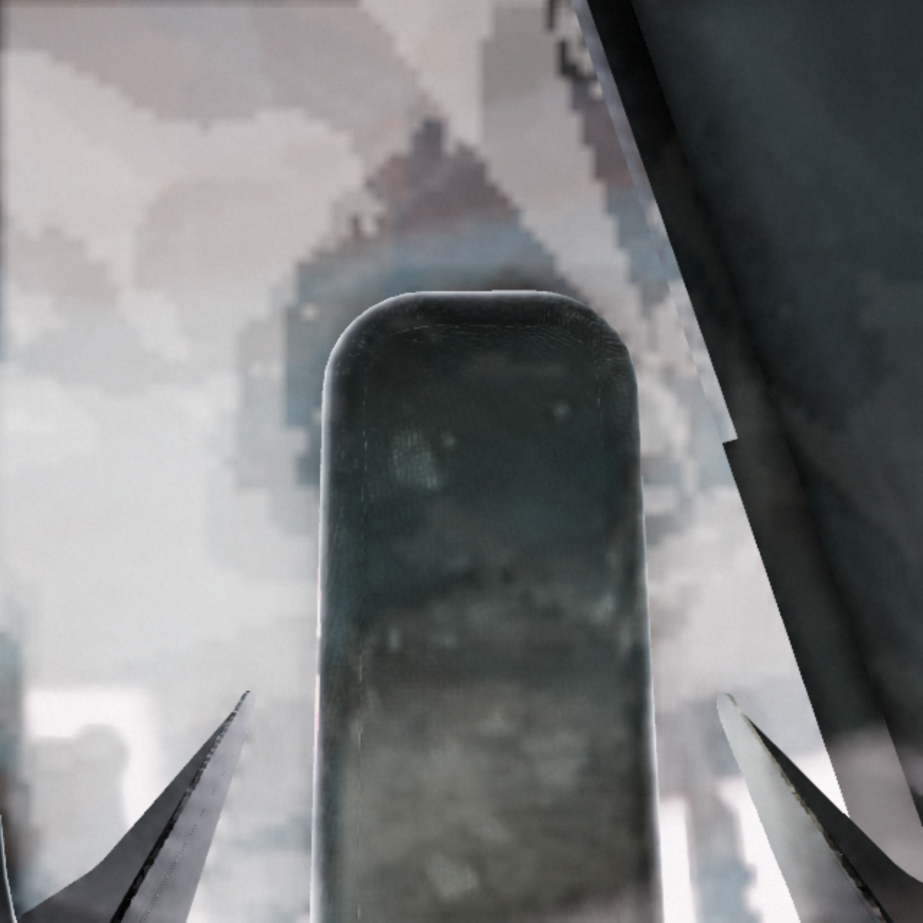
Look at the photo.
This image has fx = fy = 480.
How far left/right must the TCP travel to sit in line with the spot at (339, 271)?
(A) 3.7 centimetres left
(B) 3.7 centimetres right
(A)

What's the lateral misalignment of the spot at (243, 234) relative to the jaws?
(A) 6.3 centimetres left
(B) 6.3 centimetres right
(A)

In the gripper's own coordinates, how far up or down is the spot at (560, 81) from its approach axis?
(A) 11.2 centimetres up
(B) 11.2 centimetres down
(A)

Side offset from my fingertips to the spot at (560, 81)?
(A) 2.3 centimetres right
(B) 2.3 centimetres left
(A)

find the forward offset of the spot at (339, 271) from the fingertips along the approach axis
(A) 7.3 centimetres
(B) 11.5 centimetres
(A)

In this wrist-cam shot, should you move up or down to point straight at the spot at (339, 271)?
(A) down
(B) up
(B)

